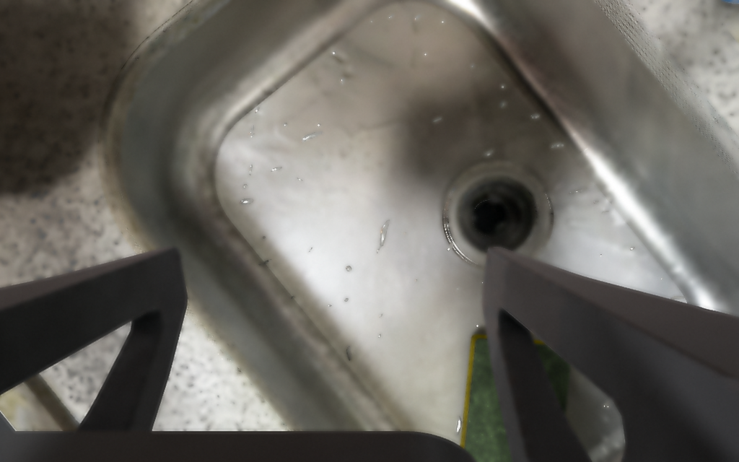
Q: closer one? the point at 290,288 / the point at 207,324
A: point at 207,324
Q: Given 20 centimetres, is the point at 499,162 nearer the camera than that?
A: No.
Q: I want to know how far the point at 369,396 is from the camera. I need it in centimeters. Just the number.
A: 44.4
